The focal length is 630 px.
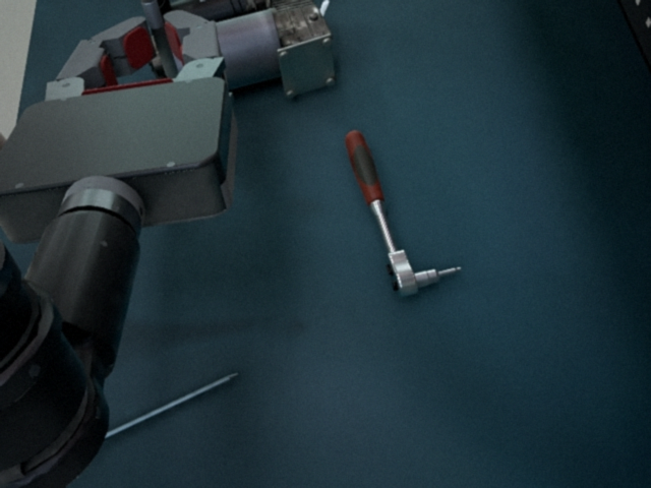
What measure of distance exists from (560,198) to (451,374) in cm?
23.0

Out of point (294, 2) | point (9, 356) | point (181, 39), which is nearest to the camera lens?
point (9, 356)

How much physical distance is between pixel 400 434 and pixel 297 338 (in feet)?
0.432

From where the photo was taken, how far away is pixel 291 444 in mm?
564

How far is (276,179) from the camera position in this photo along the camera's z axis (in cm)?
70.3

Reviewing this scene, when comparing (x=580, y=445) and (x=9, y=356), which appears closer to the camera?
(x=9, y=356)

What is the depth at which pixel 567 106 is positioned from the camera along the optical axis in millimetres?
727

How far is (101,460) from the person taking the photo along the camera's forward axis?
0.568 m

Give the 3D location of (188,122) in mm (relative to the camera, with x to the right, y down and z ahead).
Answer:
(-87, -77, 401)

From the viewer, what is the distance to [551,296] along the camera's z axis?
0.617 m

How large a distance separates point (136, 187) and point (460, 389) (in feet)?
1.162

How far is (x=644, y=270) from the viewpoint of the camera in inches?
24.54

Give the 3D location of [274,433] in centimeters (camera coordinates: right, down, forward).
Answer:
(-4.6, 17.1, 57.0)

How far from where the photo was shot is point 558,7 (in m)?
0.803

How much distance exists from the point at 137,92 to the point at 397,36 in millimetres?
445

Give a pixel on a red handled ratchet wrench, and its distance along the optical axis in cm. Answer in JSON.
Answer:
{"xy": [373, 194], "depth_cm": 65.6}

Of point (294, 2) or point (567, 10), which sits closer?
point (294, 2)

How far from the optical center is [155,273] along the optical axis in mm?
656
